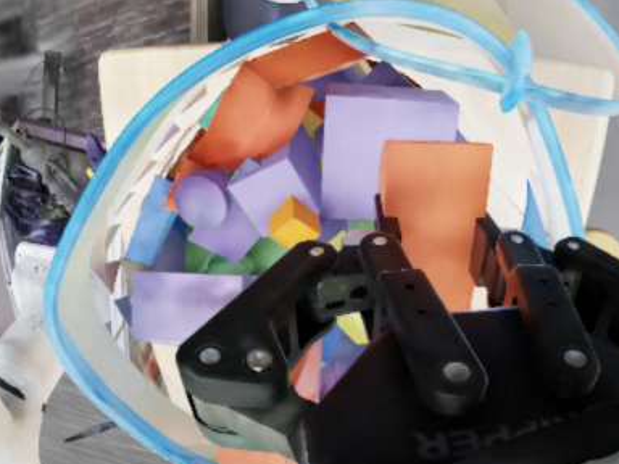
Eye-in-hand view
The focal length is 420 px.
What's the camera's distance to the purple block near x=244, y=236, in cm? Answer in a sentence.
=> The depth is 25.2 cm.
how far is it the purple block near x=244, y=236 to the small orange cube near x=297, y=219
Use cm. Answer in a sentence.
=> They're about 5.1 cm apart.
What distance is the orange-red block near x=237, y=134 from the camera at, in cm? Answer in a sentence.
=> I'd say 21.6 cm.
